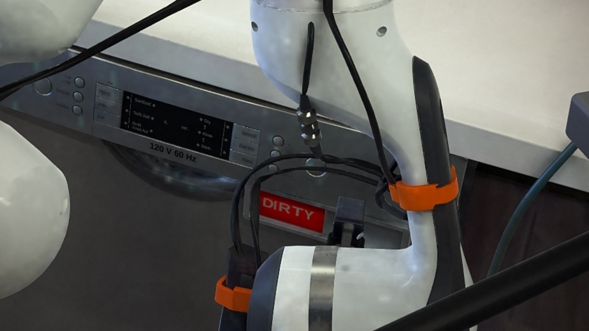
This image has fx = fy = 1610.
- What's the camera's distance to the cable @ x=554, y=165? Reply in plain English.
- It's 1.50m away.
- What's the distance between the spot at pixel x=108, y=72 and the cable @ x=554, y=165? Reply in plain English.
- About 0.46m.
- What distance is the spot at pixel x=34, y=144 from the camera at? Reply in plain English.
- 1.74m, roughly.
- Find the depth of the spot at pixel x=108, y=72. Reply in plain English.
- The camera is 1.63m from the spot at pixel x=108, y=72.
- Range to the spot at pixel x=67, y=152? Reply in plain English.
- Maybe 1.73m.
